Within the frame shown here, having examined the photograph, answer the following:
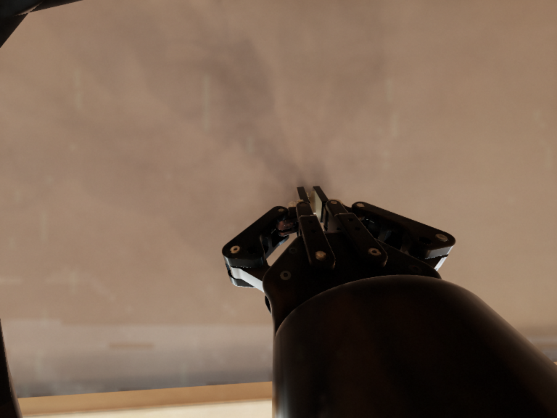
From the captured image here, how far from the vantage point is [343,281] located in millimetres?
73

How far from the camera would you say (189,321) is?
175 millimetres

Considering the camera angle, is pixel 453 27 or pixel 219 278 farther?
pixel 453 27

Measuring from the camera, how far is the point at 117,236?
0.183 m

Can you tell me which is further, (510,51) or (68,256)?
(510,51)

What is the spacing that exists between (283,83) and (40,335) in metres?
0.388

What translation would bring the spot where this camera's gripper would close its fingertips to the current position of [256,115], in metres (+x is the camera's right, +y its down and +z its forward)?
(-0.058, -0.098, 0.021)

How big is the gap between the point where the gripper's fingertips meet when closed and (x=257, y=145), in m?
0.084

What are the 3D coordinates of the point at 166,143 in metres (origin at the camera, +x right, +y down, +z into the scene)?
(-0.132, -0.077, 0.192)

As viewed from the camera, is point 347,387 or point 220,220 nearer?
point 347,387

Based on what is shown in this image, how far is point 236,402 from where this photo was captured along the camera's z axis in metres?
0.153

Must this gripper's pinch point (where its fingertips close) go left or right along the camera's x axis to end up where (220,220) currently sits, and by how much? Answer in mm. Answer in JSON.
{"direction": "left", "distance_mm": 96}

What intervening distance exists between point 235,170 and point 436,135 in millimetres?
243

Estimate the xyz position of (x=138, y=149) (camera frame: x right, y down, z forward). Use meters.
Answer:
(-0.165, -0.069, 0.191)

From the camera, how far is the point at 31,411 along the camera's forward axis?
0.506 ft

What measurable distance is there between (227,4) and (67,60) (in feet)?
0.689

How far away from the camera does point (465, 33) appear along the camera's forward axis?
20.6cm

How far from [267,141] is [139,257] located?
0.640ft

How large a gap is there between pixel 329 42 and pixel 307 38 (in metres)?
0.028

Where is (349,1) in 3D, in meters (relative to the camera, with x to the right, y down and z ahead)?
(0.092, -0.266, 0.209)

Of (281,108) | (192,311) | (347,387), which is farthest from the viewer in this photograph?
(281,108)

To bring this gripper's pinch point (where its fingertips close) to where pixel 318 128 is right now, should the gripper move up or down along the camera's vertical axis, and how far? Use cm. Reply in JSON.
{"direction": "up", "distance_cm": 8.2}

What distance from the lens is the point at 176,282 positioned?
0.179 m

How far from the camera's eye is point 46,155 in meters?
0.190

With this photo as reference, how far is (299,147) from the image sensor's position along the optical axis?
19.3 centimetres

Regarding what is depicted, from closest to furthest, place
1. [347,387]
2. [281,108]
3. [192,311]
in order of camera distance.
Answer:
[347,387] < [192,311] < [281,108]

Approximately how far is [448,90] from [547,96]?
0.121 metres
